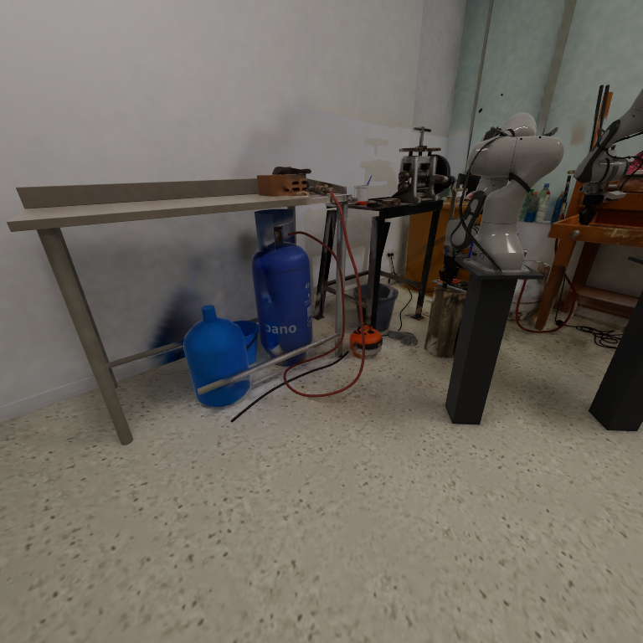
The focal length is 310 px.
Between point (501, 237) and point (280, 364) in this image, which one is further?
point (280, 364)

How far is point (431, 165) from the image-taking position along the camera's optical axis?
1862 millimetres

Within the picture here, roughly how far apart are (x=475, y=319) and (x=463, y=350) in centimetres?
15.7

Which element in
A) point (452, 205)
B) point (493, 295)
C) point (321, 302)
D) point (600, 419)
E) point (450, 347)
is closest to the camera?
point (493, 295)

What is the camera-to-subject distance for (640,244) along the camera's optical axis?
4.436ft

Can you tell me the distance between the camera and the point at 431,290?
2626 mm

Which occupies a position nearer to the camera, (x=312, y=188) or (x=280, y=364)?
(x=312, y=188)

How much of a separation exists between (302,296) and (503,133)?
101.9cm

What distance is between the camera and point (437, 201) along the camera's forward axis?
185.7 centimetres

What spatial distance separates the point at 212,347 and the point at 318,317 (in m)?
1.092

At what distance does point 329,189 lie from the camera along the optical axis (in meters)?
1.359

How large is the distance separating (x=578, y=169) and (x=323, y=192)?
1.161 meters

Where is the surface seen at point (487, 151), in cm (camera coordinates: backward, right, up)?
(-95.6, 51.2, 52.2)

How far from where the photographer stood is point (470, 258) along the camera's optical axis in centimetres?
112.0

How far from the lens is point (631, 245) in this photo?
54.15 inches

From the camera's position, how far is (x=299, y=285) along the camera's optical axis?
1.548m

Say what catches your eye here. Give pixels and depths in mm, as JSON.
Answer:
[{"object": "bright blue container", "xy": [210, 357], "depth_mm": 1328}, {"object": "blue gas cylinder", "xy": [271, 275], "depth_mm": 1490}, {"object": "rolling mill", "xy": [430, 179], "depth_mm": 1892}, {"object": "hollow brick", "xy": [266, 188], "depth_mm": 1451}]

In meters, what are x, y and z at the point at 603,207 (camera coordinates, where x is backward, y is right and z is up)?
(-1.628, 1.478, 0.599)
